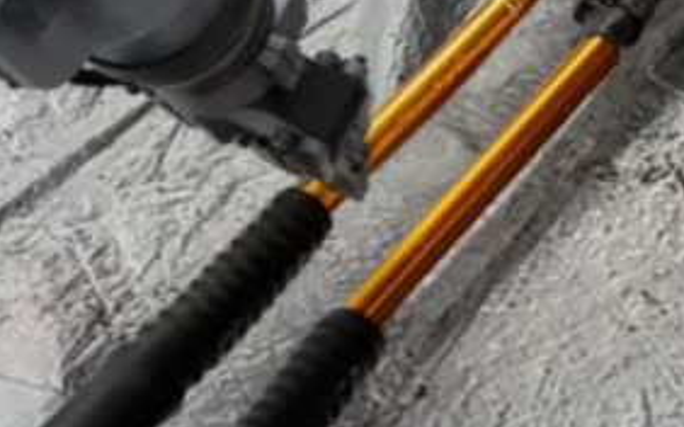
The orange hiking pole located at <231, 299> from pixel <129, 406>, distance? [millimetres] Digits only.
64
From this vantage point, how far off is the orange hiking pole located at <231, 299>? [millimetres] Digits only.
745
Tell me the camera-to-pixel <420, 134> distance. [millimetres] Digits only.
881
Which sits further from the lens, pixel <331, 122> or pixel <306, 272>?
pixel <306, 272>
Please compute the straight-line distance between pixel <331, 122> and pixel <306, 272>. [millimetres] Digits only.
139
